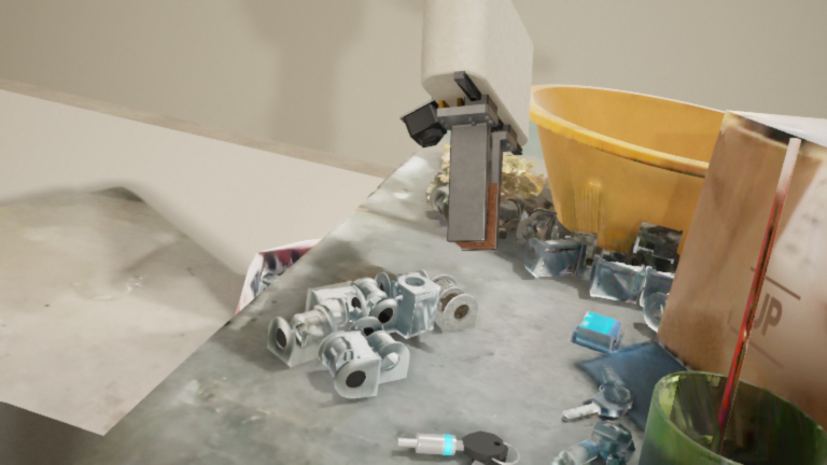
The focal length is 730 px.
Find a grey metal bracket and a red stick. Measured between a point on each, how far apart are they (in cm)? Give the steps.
Grey metal bracket: at (558, 257), depth ≈ 67.1 cm
Red stick: at (733, 377), depth ≈ 40.9 cm
Difference across the image ≈ 7.4 cm
Depth difference = 67.1 − 40.9 = 26.2 cm
Distance = √(difference across the image² + depth difference²) = √(7.4² + 26.2²) = 27.2 cm
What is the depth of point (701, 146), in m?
0.917
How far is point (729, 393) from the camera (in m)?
0.409
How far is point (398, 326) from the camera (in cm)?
53.6
